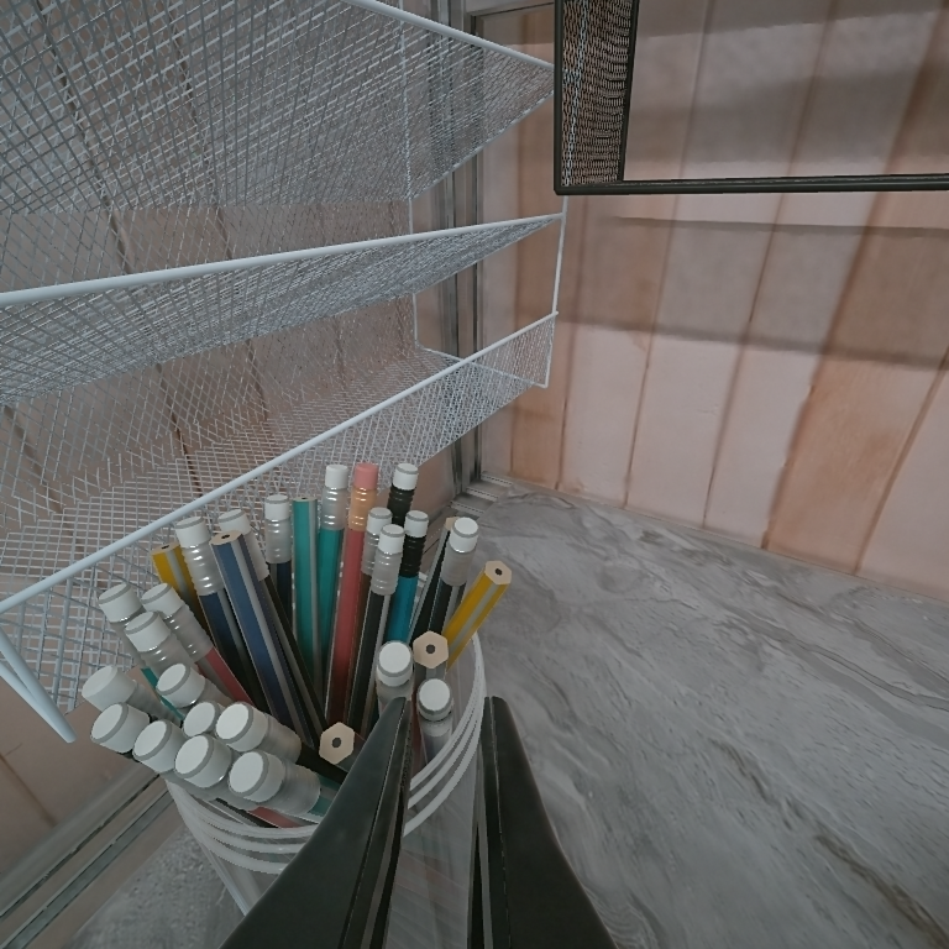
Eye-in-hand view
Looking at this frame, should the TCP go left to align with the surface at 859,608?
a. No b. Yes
a.
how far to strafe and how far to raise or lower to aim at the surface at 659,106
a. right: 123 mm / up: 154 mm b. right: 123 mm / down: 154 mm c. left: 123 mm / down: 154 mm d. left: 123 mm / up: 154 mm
a.
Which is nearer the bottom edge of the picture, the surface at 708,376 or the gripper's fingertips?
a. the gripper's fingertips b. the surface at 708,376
a.
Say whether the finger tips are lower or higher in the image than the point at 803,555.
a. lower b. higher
a.
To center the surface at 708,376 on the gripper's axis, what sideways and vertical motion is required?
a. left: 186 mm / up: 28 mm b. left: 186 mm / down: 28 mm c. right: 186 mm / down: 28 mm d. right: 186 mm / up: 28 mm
c.
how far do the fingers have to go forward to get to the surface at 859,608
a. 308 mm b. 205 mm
b.
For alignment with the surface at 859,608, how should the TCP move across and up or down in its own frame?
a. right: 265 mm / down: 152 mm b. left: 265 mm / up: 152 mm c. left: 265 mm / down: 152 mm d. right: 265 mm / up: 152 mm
a.
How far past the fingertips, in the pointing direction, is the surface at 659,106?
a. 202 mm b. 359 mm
b.
